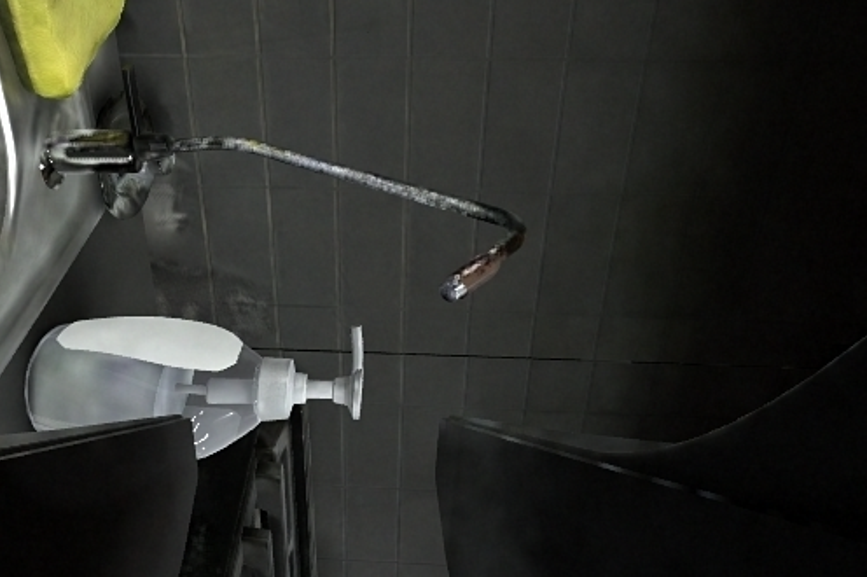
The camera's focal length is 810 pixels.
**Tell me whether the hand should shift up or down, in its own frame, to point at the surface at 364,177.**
Down.

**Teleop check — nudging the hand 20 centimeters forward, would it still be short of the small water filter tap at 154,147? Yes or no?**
Yes.

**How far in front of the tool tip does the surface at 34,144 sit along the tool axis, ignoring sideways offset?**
28.2 centimeters.

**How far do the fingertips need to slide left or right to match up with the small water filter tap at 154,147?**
9.0 centimeters left.

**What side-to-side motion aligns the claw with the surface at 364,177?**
1.5 centimeters right.

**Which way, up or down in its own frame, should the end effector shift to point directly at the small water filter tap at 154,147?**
Down.

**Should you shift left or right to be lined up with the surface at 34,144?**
Left.

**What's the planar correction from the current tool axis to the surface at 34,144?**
14.8 centimeters left, 8.9 centimeters down.

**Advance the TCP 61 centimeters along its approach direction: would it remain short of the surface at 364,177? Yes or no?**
No.

